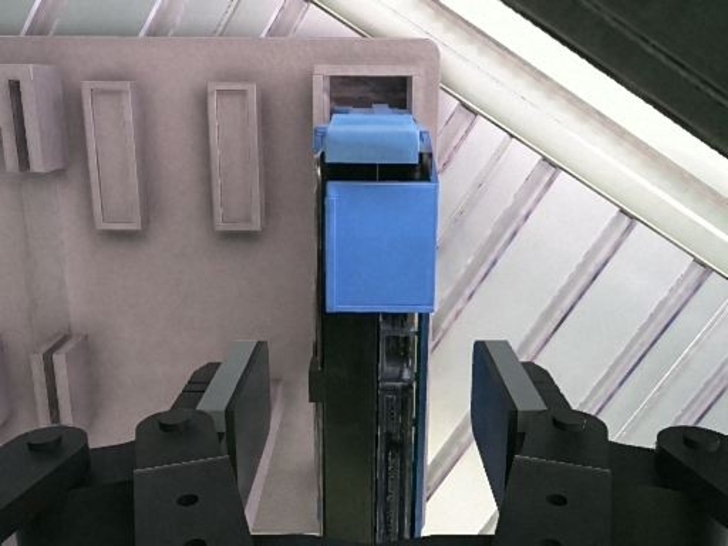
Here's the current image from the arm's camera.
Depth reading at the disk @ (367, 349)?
0.152 meters.
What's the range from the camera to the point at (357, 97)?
0.281 meters.
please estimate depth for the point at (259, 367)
0.145 meters.
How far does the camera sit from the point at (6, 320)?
0.307 meters.
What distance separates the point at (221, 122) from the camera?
0.273 meters.
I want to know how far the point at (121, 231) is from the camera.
0.296 meters.
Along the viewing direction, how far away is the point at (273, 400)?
0.291 meters.
